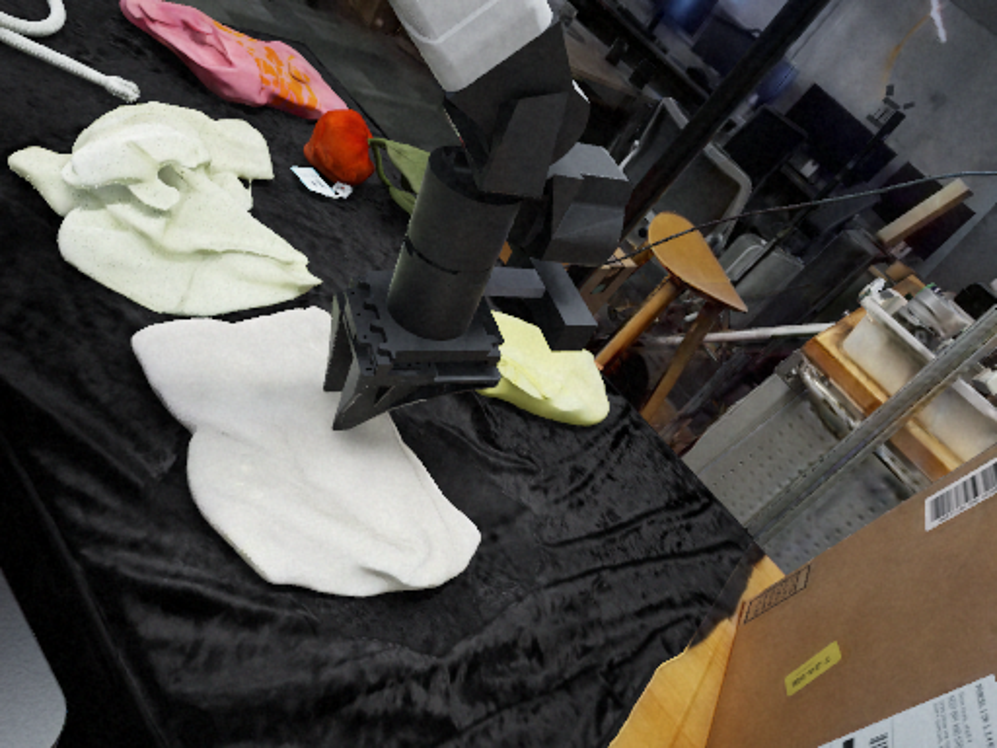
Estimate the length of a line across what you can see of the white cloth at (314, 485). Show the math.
Actual span ≈ 24.4 cm
Edges: (199, 319), (388, 592)
Span in the image = sqrt((388 - 199)^2 + (592 - 319)^2) = 332 px
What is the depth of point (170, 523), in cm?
39.3
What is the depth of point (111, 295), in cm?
48.1
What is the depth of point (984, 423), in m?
1.11
